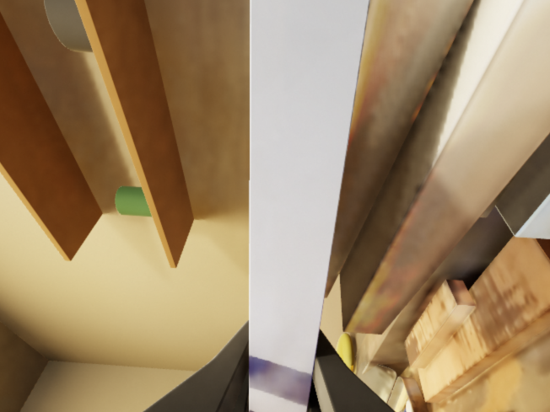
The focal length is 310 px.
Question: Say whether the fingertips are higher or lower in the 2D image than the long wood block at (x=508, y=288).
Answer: lower

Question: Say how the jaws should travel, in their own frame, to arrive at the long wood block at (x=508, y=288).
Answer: right 0.181 metres; down 0.065 metres; forward 0.131 metres

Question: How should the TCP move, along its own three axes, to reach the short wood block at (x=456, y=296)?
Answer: right 0.165 metres; down 0.099 metres; forward 0.167 metres

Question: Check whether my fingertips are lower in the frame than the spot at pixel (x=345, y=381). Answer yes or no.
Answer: no

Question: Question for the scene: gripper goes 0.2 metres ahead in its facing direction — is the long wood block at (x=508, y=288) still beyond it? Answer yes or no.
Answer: no

